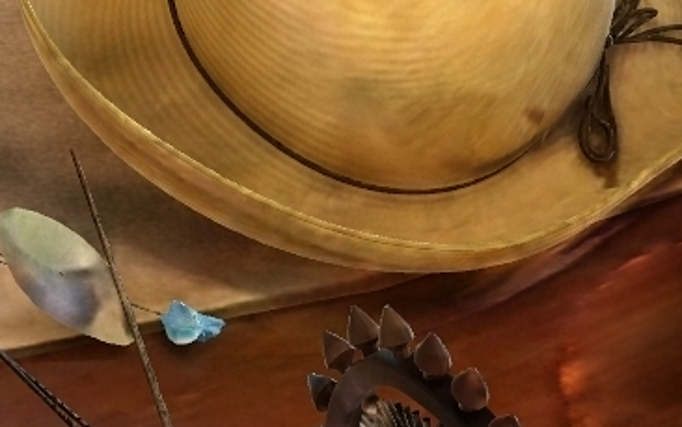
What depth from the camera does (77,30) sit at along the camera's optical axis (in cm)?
120.6

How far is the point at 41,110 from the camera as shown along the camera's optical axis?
121.2 centimetres

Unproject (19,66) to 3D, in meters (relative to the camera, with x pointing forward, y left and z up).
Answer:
(1.235, 0.134, 0.061)

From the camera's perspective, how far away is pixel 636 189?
44.63 inches

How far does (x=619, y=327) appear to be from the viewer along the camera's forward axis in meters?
1.125

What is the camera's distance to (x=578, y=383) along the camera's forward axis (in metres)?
1.100

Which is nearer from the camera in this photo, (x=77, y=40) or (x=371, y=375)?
(x=371, y=375)

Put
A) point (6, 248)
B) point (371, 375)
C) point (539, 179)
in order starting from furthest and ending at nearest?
point (539, 179), point (6, 248), point (371, 375)

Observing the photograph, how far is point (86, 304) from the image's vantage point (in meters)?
1.096

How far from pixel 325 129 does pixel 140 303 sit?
9.6 cm

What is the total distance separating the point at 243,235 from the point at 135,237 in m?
0.042

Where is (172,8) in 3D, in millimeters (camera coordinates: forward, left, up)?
(1172, 66, 81)

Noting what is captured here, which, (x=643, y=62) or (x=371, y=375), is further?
(x=643, y=62)

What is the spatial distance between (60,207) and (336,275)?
0.114 m

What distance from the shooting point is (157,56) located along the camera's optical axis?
1.172 meters

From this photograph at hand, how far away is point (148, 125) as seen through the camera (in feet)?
3.811

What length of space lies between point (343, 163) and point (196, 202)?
0.202 ft

